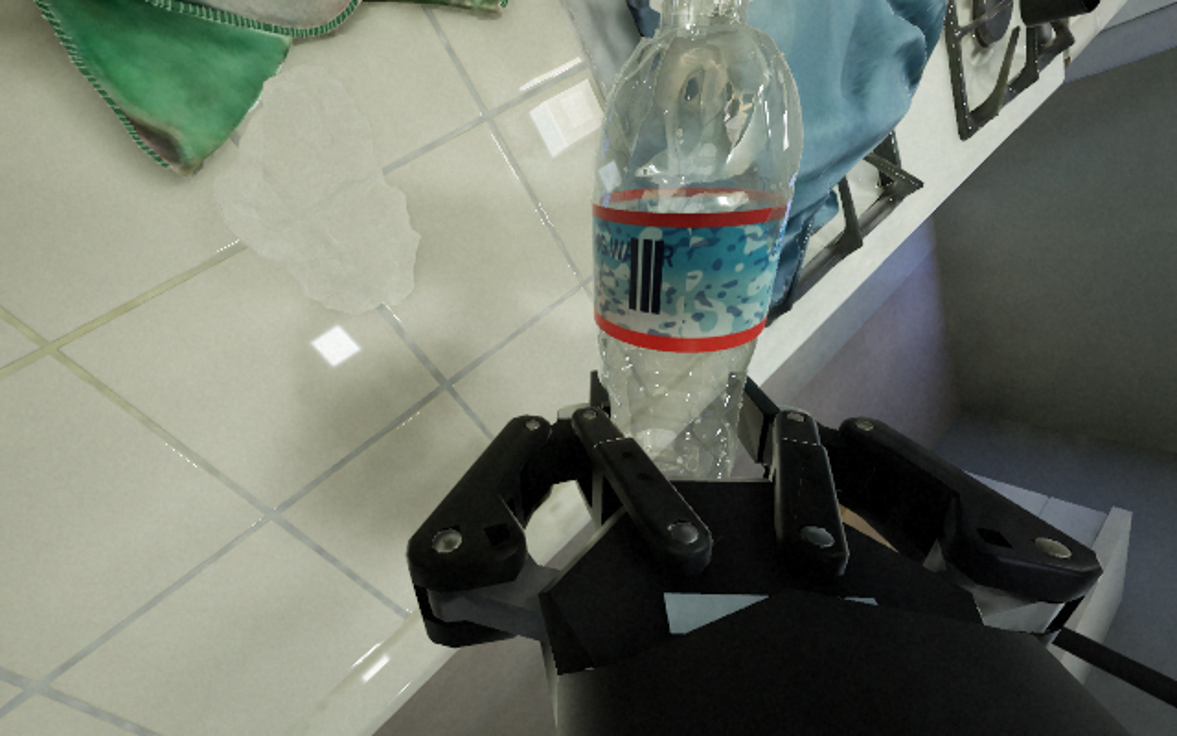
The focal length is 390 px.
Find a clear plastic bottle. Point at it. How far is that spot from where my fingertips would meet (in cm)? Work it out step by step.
Where the fingertips would meet: pixel (664, 390), depth ≈ 17.6 cm
Clear plastic bottle: pixel (668, 241), depth ≈ 10.5 cm
Forward = object depth - fingertip depth = 10.5 - 17.6 = -7.1 cm
Right of the fingertips ≈ -1.3 cm
Down from the fingertips ≈ -4.4 cm
Total distance = √(forward² + right² + down²) = √((-7.1)² + (-1.3)² + (-4.4)²) = 8.5 cm
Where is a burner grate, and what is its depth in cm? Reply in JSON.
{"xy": [854, 227], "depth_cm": 36.0}
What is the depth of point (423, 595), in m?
0.085
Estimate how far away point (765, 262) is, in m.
0.112
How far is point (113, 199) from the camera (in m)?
0.161
